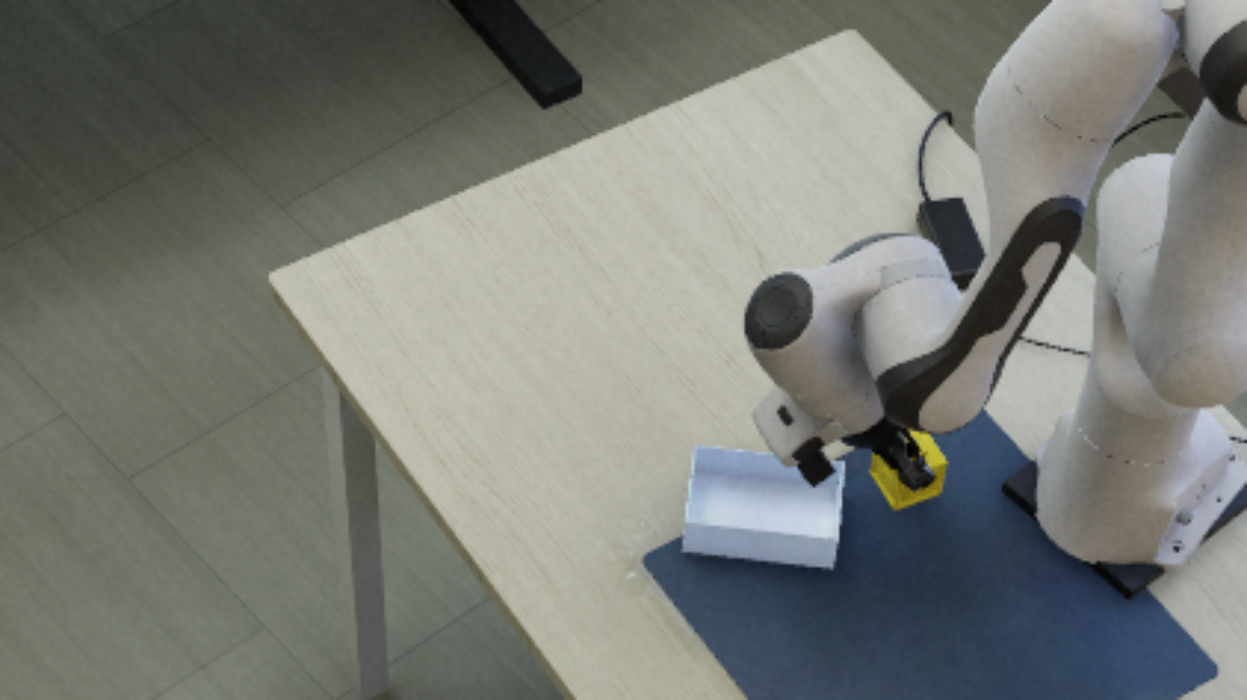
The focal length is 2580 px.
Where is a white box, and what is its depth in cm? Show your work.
Pixel: (754, 509)
Edges: (688, 498), (838, 515)
Apparent span = √((838 - 688)² + (515 - 498)²) = 151 px
Physical span ≈ 14.7 cm
Distance from the camera = focal length · physical span / apparent span = 2580 · 14.7 / 151 = 251.2 cm
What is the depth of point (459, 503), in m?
2.50
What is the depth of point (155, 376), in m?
3.52
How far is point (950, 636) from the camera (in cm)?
243.2
